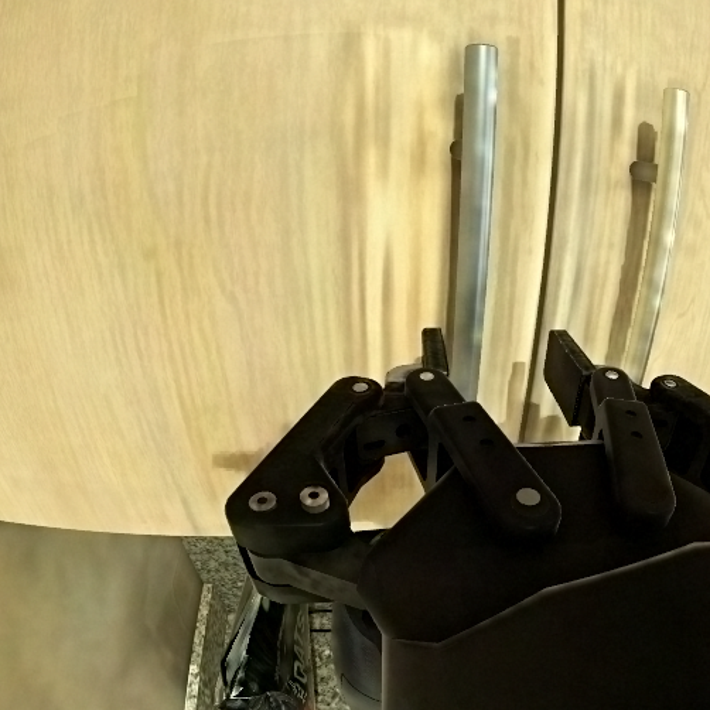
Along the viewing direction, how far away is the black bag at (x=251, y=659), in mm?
Approx. 435mm.
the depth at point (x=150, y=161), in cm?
Approx. 17cm.
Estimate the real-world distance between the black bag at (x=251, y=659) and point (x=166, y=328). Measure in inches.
Approx. 17in.
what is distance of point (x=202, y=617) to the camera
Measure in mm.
Approx. 672mm.
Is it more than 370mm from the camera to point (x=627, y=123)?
No.
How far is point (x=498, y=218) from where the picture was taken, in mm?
Approx. 183mm.
